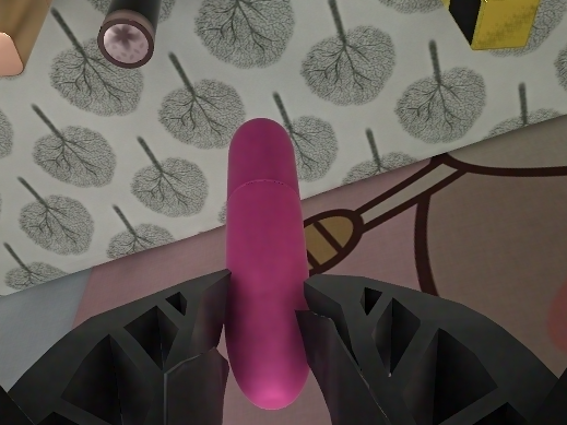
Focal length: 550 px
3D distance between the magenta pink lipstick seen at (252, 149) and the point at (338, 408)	0.08 m
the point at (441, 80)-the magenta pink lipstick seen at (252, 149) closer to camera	the magenta pink lipstick seen at (252, 149)
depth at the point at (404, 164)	0.36 m
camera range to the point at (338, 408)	0.08 m
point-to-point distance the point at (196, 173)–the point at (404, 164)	0.13 m
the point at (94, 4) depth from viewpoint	0.27 m
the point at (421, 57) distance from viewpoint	0.31 m
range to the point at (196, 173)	0.36 m
